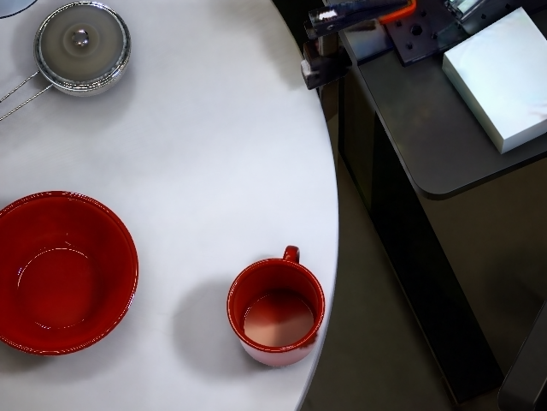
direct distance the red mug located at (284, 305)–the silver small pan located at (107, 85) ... 0.29 m
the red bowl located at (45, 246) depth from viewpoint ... 2.02 m
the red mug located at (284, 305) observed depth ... 1.99 m
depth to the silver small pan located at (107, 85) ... 2.06 m
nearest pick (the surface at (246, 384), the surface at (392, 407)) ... The surface at (246, 384)
